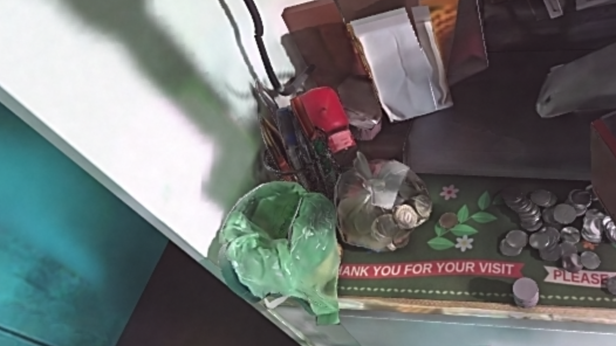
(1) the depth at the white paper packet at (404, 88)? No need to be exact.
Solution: 23 in.
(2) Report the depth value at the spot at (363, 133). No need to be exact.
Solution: 26 in.
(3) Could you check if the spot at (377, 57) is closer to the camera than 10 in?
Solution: No.
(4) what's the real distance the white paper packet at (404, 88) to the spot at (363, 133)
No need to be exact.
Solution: 4 in.
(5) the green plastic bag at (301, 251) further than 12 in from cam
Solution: Yes.
